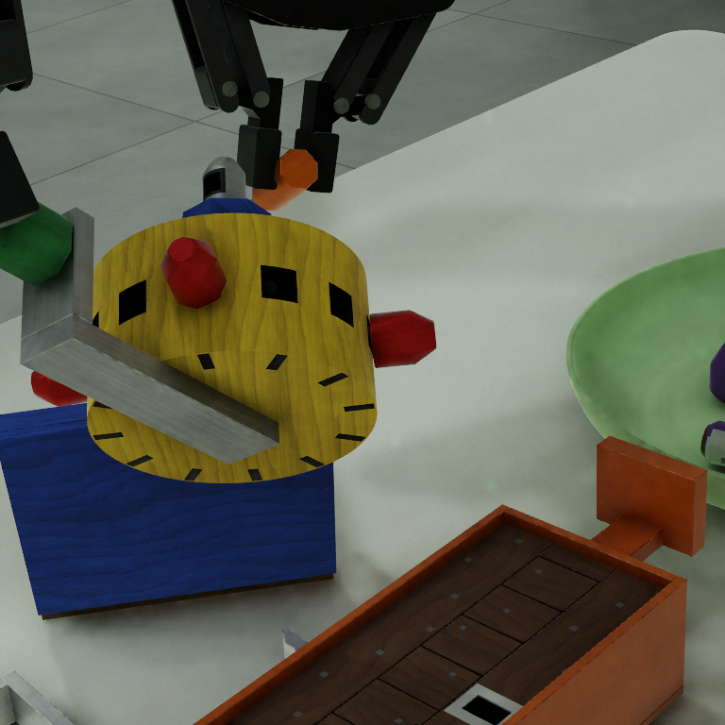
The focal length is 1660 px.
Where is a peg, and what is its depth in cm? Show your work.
Pixel: (395, 332)
Opposite edges: (399, 310), (404, 365)
Span in the image = sqrt((404 - 399)**2 + (365 - 310)**2) = 55 px
True span ~ 1.3 cm
Distance = focal length * true span / span in the image = 1660 * 1.3 / 55 = 39.2 cm
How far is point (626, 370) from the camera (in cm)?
63.6
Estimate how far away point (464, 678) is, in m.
0.439
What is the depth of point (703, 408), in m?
0.613
